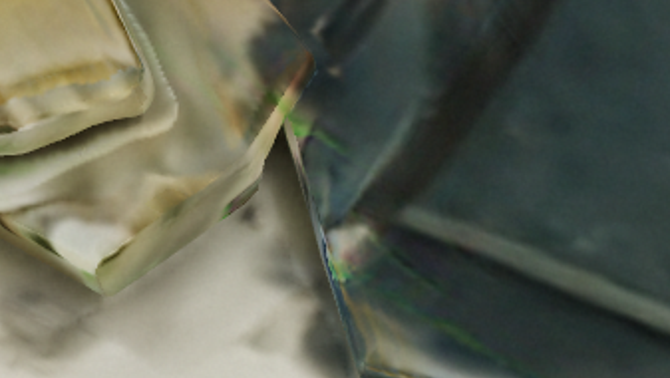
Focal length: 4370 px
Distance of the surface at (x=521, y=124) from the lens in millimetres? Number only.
786
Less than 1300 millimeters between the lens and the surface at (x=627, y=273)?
Yes.
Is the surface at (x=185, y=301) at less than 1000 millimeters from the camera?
Yes.
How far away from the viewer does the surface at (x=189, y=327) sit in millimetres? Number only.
789
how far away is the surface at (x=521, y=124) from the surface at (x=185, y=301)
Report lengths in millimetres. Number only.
69
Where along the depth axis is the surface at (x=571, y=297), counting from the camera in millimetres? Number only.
781
